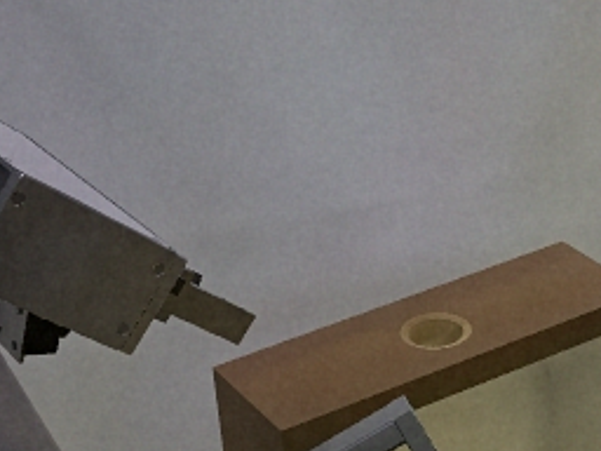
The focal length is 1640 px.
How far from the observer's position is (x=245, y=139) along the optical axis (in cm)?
101.0

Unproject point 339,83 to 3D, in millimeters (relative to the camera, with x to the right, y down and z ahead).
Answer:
(24, -87, 1014)

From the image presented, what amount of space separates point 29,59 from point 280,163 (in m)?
0.173

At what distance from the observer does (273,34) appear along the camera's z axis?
0.993 m

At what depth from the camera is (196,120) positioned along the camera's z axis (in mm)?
994

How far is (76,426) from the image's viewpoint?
1.019m

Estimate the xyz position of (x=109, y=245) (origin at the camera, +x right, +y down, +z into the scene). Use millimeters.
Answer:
(-70, 7, 601)

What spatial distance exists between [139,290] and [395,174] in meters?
0.449

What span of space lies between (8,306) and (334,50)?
38.1cm

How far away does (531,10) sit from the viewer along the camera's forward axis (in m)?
1.031

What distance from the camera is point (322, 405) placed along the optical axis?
30.60 inches

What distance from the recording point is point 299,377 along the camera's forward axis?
0.801 metres

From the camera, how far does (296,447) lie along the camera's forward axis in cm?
76.8

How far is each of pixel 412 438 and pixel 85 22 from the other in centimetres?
50.0

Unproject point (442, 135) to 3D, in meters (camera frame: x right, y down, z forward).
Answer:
(0.090, -0.057, 1.044)

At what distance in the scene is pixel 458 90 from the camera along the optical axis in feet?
3.399
